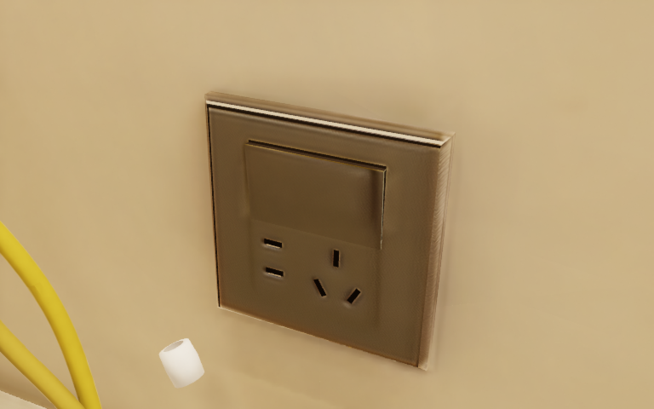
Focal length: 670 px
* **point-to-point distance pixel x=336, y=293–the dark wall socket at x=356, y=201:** 0.04 m
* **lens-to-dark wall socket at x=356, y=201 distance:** 0.23 m
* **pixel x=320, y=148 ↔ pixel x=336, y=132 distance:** 0.01 m
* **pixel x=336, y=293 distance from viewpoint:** 0.25 m
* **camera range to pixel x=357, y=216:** 0.23 m
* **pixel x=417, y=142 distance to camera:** 0.21 m
